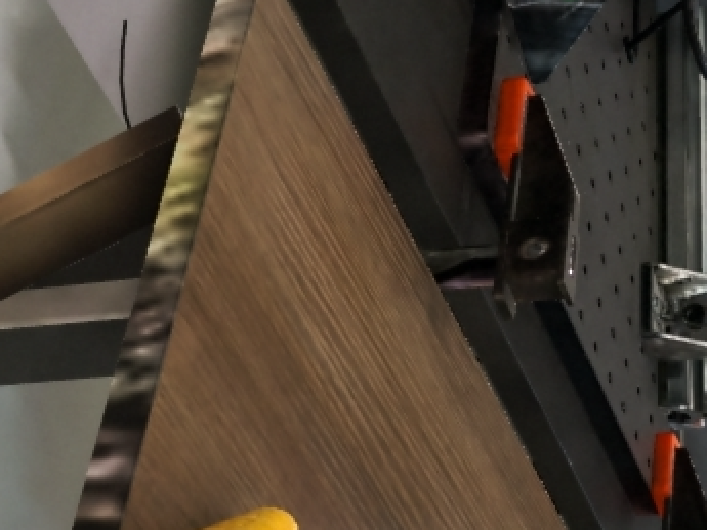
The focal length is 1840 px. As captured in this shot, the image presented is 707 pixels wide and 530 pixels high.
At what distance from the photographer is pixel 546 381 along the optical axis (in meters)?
0.83

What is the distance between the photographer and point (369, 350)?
2.121 ft

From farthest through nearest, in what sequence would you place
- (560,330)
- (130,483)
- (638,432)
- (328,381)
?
(638,432) → (560,330) → (328,381) → (130,483)

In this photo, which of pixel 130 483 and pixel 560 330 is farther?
pixel 560 330

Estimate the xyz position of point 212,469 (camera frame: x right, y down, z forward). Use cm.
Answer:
(-4.0, 5.8, 52.2)

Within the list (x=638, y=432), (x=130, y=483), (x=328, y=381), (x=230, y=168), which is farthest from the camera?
(x=638, y=432)

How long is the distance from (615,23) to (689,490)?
0.784ft

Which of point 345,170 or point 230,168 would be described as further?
point 345,170

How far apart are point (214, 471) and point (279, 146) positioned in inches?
4.68

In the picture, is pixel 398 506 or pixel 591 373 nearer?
pixel 398 506

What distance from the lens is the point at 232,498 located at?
20.98 inches

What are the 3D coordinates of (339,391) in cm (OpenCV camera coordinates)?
(-0.5, 4.2, 61.7)

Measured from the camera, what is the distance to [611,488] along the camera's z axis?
0.91 meters

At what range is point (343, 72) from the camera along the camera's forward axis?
0.66m

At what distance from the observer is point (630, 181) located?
37.80 inches

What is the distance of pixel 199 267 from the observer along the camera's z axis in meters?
0.53

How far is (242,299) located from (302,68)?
99mm

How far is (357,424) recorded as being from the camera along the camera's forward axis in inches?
24.76

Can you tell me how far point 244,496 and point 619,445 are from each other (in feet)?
1.29

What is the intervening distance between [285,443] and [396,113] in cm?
15.8

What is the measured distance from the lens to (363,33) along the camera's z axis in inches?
25.80

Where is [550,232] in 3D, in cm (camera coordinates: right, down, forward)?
(7.4, -1.2, 71.1)

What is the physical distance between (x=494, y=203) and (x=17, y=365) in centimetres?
34.1
